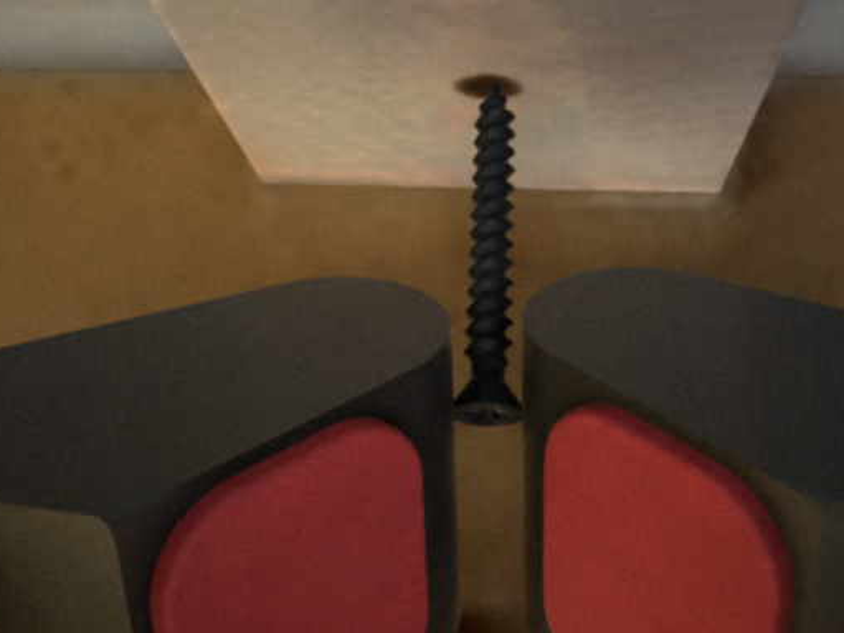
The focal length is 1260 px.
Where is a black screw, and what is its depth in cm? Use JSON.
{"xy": [488, 382], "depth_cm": 13.5}
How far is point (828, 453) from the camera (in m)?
0.107
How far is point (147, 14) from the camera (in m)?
0.226
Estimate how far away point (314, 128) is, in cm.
17.4
